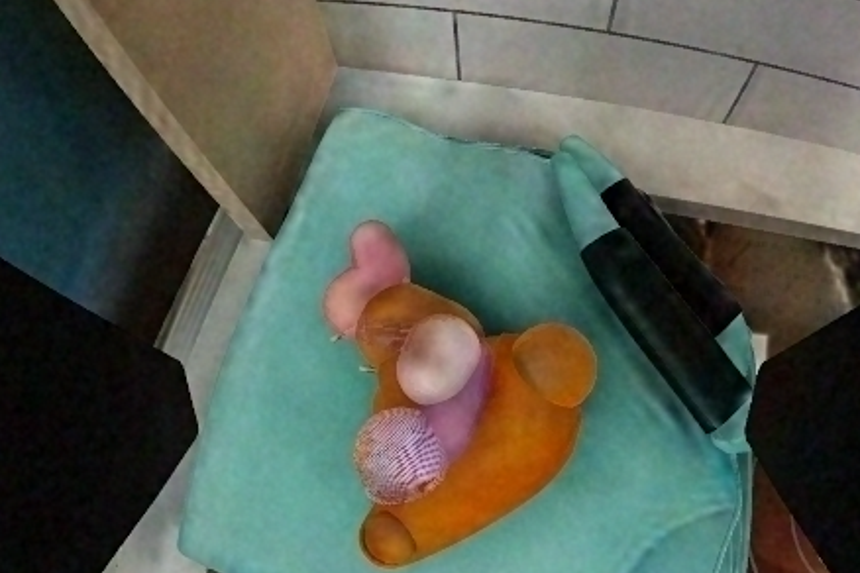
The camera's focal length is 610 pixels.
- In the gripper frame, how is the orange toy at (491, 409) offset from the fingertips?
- right: 0.1 in / down: 1.1 in / forward: 1.6 in
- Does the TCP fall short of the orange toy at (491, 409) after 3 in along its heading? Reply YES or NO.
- NO
